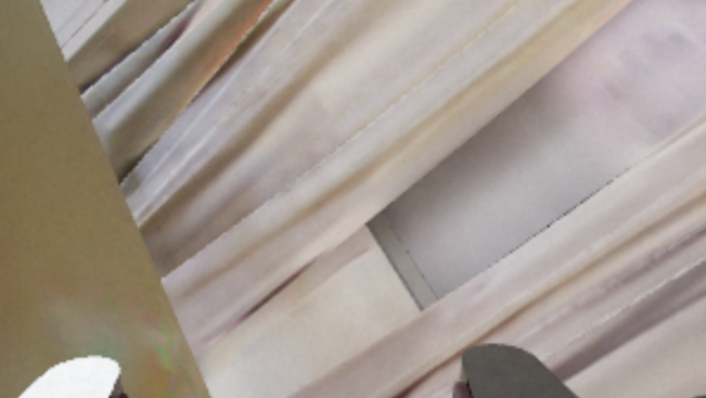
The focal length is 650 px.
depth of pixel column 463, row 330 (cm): 145
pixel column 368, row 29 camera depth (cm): 170
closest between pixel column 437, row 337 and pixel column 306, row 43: pixel column 437, row 337
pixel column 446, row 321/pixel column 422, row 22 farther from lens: pixel column 422, row 22
